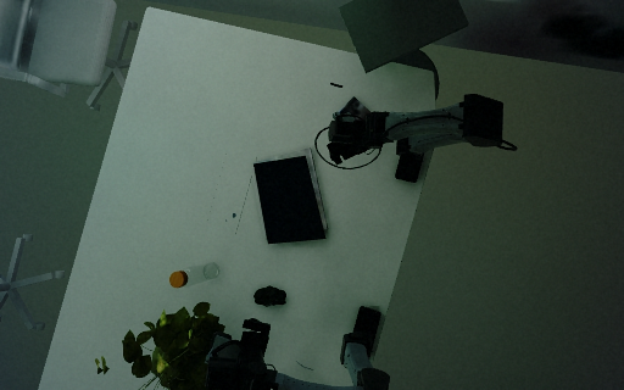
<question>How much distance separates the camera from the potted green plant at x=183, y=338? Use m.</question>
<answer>The camera is separated from the potted green plant at x=183, y=338 by 1.07m.</answer>
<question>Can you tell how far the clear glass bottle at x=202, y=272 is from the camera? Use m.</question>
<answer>The image puts the clear glass bottle at x=202, y=272 at a depth of 1.20m.</answer>
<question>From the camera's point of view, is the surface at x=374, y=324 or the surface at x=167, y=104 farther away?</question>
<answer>Of the surface at x=167, y=104 and the surface at x=374, y=324, the one sitting further away is the surface at x=167, y=104.</answer>
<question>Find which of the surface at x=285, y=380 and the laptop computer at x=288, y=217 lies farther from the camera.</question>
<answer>Depth comparison of the surface at x=285, y=380 and the laptop computer at x=288, y=217: the farther is the laptop computer at x=288, y=217.</answer>
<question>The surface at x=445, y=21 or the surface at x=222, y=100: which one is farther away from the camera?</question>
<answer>In this photo, of the surface at x=445, y=21 and the surface at x=222, y=100, the more distant one is the surface at x=222, y=100.</answer>
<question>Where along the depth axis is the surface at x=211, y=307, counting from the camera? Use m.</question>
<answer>The depth of the surface at x=211, y=307 is 1.31m.</answer>
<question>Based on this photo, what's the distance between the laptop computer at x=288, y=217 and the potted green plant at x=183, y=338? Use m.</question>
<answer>The 3D distance between the laptop computer at x=288, y=217 and the potted green plant at x=183, y=338 comes to 0.48m.</answer>
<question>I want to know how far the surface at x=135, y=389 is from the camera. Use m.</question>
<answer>The image puts the surface at x=135, y=389 at a depth of 1.35m.</answer>
